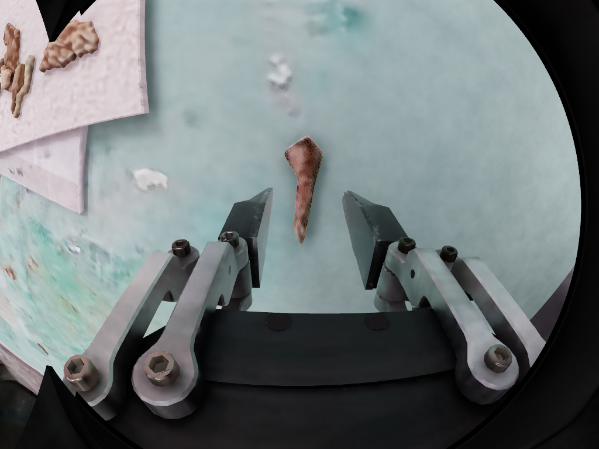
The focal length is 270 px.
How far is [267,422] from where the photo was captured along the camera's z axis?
0.104 feet

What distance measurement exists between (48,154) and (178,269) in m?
0.199

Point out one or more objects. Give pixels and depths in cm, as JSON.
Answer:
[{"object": "narrow beige fragment", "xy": [19, 101], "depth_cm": 11.2}, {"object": "reddish brown shard", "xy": [310, 157], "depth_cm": 15.2}]

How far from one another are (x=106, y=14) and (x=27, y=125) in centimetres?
11.0

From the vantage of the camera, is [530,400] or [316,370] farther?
[316,370]

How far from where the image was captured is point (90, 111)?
128 mm

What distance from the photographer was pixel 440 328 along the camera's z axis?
0.047m

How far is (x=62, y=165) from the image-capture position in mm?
150

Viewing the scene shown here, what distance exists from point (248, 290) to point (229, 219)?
0.086 ft

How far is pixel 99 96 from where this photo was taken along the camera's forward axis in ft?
0.408

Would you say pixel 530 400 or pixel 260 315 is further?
pixel 260 315

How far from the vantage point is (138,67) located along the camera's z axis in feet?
0.390

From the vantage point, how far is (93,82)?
0.119 m

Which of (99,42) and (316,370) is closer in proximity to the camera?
(316,370)

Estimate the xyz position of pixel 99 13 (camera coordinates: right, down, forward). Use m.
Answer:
(-0.122, -0.128, 0.098)

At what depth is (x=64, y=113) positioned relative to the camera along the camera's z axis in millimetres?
126

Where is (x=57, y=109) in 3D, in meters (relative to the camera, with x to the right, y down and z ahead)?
(-0.168, -0.080, 0.124)

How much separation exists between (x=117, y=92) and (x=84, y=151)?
0.203 feet
